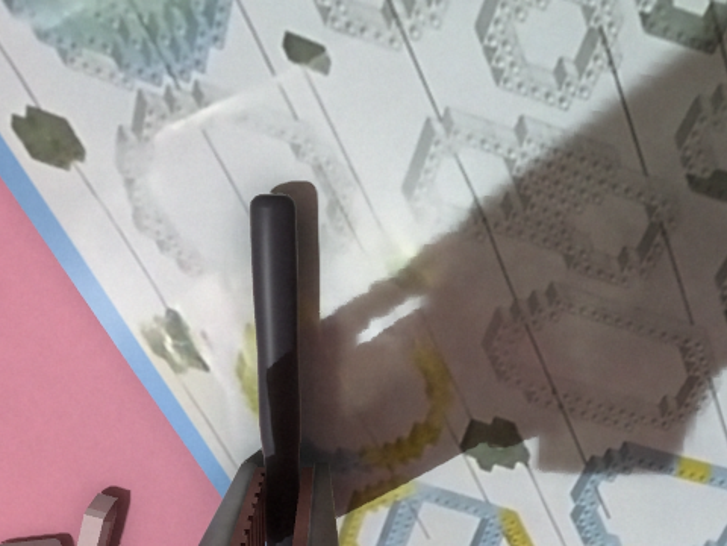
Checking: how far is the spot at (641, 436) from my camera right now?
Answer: 11.3 centimetres
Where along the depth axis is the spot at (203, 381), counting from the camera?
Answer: 10.0 centimetres
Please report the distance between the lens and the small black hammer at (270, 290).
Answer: 8.4 centimetres
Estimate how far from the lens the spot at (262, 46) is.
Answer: 8.2 centimetres
